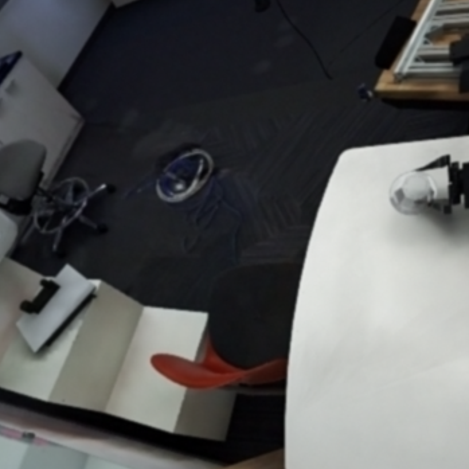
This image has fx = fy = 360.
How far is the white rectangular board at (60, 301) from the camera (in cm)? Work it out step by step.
Real span ≈ 29.6 cm
Edges: (25, 339), (84, 277)
Span in pixels = √((84 - 25)² + (339 - 277)²) = 86 px
Distance = focal length × real span / span in pixels = 360 × 29.6 / 86 = 123.9 cm
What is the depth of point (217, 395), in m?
1.457
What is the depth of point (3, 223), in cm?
114.9
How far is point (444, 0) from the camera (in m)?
1.139
